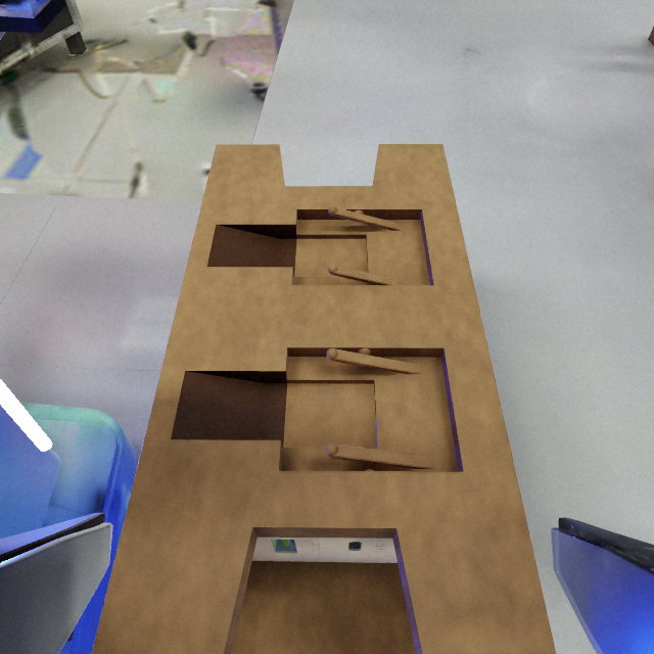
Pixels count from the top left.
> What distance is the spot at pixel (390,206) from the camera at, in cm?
13.1 centimetres.
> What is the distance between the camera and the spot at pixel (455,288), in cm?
11.4 centimetres.
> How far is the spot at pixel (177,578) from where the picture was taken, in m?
0.078 metres.
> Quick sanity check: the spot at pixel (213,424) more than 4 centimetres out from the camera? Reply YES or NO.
YES.
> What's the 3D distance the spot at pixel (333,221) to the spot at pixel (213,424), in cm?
6.4 centimetres.
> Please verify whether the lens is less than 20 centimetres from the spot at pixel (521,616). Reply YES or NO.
YES.
